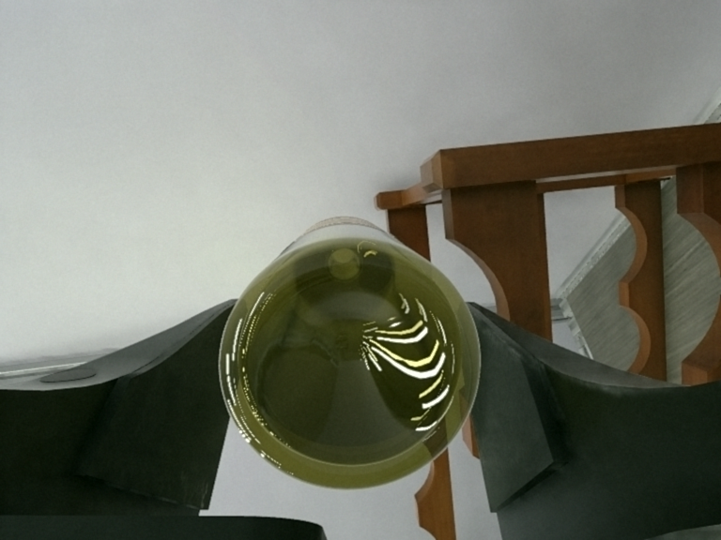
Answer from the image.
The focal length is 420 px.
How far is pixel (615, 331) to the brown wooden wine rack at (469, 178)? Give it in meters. A straight line from pixel (615, 331) to the brown wooden wine rack at (469, 178) would be 0.415 meters long.
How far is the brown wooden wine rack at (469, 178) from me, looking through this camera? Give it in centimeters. In this image, the depth of the brown wooden wine rack at (469, 178) is roughly 16.9 centimeters.
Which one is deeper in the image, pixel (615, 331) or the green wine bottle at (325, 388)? Of the green wine bottle at (325, 388) and pixel (615, 331), the one with the larger depth is pixel (615, 331).
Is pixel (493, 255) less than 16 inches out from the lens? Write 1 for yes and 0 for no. 1
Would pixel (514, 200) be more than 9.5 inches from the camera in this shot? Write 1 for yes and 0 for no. 0
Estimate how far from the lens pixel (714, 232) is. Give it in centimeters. In camera coordinates, pixel (714, 232) has a depth of 19.1 centimeters.
